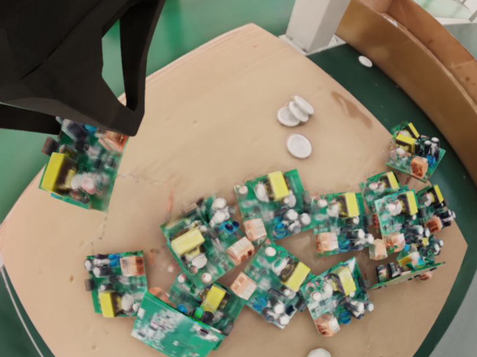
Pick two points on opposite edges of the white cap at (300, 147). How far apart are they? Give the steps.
True size ≈ 2.0 cm
Opposite edges: (289, 136), (308, 155)
Size in the image = sqrt((308 - 289)^2 + (155 - 136)^2) = 27 px
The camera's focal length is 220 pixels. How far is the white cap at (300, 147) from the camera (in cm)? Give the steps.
Depth = focal length * true size / size in the image = 220 * 2.0 / 27 = 16.3 cm
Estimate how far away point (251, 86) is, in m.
0.178
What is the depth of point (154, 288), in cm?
10.9
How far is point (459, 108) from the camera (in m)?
0.156
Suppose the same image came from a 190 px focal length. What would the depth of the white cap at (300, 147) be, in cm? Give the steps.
Depth = focal length * true size / size in the image = 190 * 2.0 / 27 = 14.1 cm
